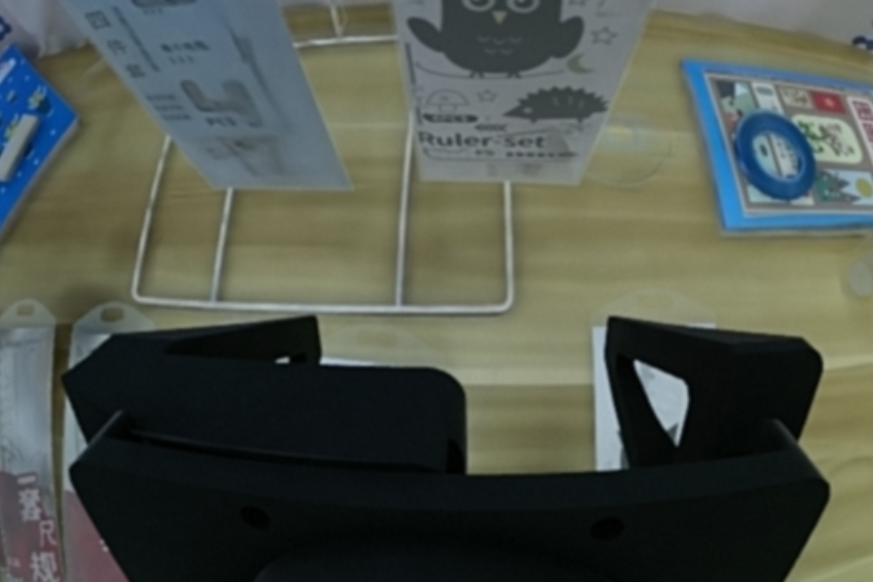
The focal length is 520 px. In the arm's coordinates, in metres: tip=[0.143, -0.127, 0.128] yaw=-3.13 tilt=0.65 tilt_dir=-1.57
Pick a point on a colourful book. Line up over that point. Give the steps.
Colourful book: at (845, 188)
Where the gripper would land: (468, 376)
Gap right in the picture ≈ 0.281 m
Gap up in the picture ≈ 0.126 m
Picture right, in the arm's axes = (cos(yaw), sin(yaw)) = (cos(-3.13), sin(-3.13)) = (-1.000, -0.012)
Picture up, in the arm's axes = (-sin(yaw), cos(yaw)) = (0.012, -1.000)
Move = gap right · picture right + gap up · picture up = 0.281 · (-1.000, -0.012) + 0.126 · (0.012, -1.000) = (-0.279, -0.129) m
Goal = tip + move = (0.143, -0.127) + (-0.279, -0.129) = (-0.136, -0.256) m
Distance to move = √((-0.279)² + (-0.129)²) = 0.307 m
Lined up before the move (within 0.02 m)? 0.307 ≥ 0.02, so no
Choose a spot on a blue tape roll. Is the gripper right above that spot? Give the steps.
Blue tape roll: at (742, 150)
Where the gripper would land: (468, 376)
Gap right in the picture ≈ 0.186 m
Gap up in the picture ≈ 0.145 m
Picture right, in the arm's axes = (cos(yaw), sin(yaw)) = (cos(-3.13), sin(-3.13)) = (-1.000, -0.012)
Picture up, in the arm's axes = (-sin(yaw), cos(yaw)) = (0.012, -1.000)
Move = gap right · picture right + gap up · picture up = 0.186 · (-1.000, -0.012) + 0.145 · (0.012, -1.000) = (-0.184, -0.147) m
Goal = tip + move = (0.143, -0.127) + (-0.184, -0.147) = (-0.041, -0.274) m
Distance to move = √((-0.184)² + (-0.147)²) = 0.236 m
Lined up (within 0.02 m)? 0.236 ≥ 0.02, so no
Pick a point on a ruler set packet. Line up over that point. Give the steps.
Ruler set packet: at (31, 539)
Where the gripper would land: (468, 376)
Gap right in the picture ≈ -0.318 m
Gap up in the picture ≈ -0.146 m
Picture right, in the arm's axes = (cos(yaw), sin(yaw)) = (cos(-3.13), sin(-3.13)) = (-1.000, -0.012)
Picture up, in the arm's axes = (-sin(yaw), cos(yaw)) = (0.012, -1.000)
Move = gap right · picture right + gap up · picture up = -0.318 · (-1.000, -0.012) + (-0.146) · (0.012, -1.000) = (0.316, 0.150) m
Goal = tip + move = (0.143, -0.127) + (0.316, 0.150) = (0.459, 0.023) m
Distance to move = √(0.316² + 0.150²) = 0.350 m
Lined up before the move (within 0.02 m)? 0.350 ≥ 0.02, so no
